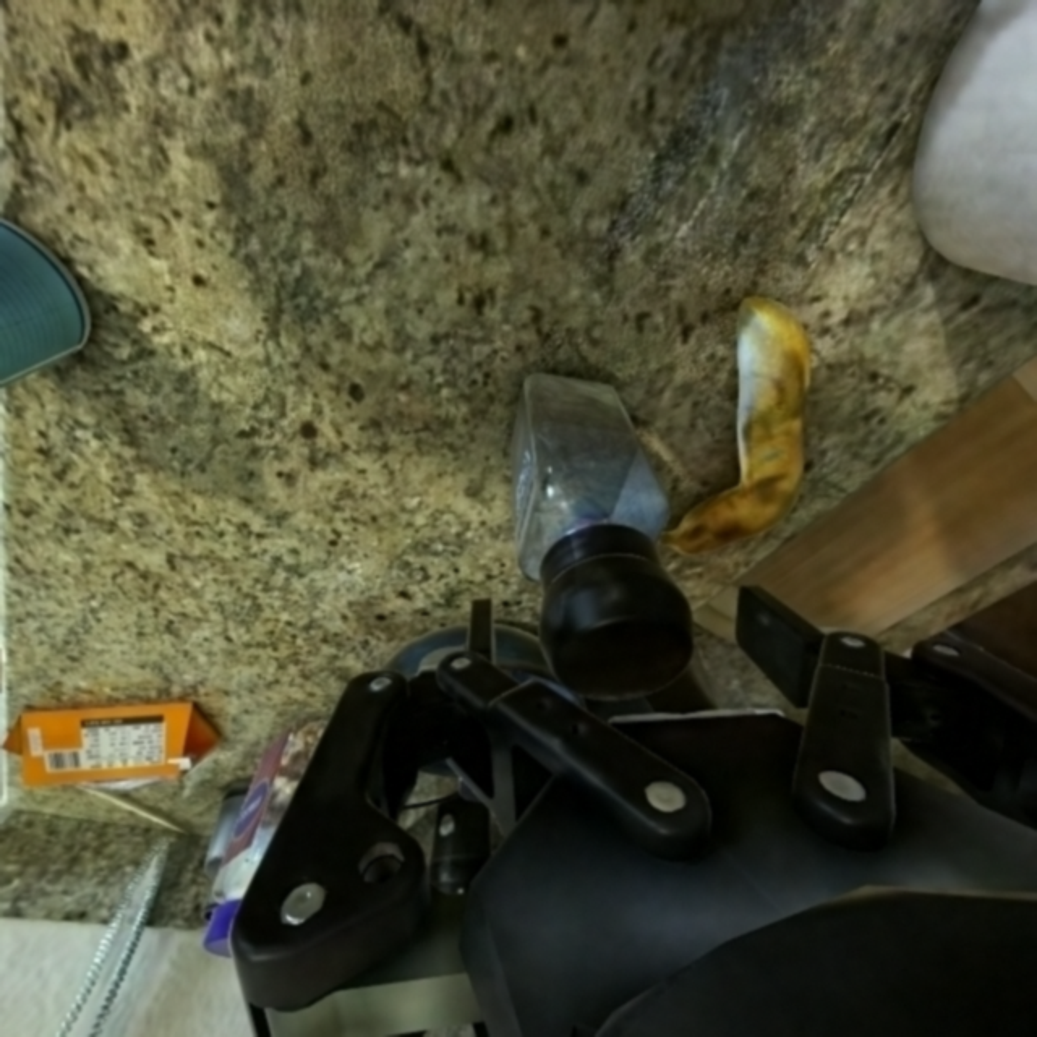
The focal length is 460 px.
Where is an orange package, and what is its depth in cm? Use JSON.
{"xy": [183, 738], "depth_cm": 45.6}
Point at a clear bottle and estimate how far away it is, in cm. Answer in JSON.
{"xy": [605, 460], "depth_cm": 19.4}
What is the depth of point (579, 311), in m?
0.246
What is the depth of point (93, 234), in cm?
21.5
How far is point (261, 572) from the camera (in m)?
0.356
